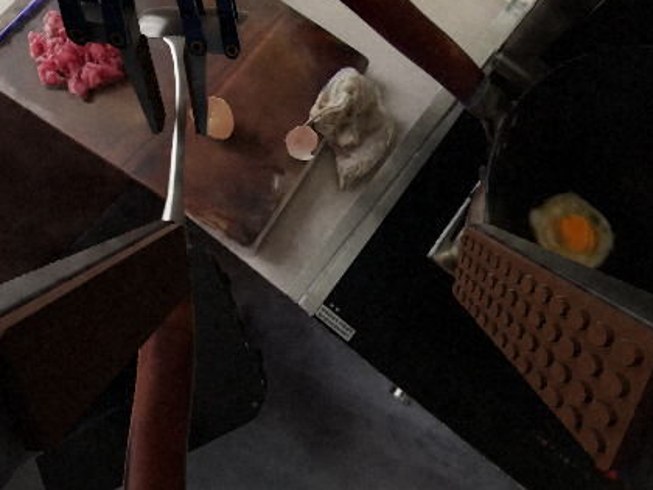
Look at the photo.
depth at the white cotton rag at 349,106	41.9 centimeters
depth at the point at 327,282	42.5 centimeters
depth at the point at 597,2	40.3 centimeters
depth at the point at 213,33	17.6 centimeters
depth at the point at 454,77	28.1 centimeters
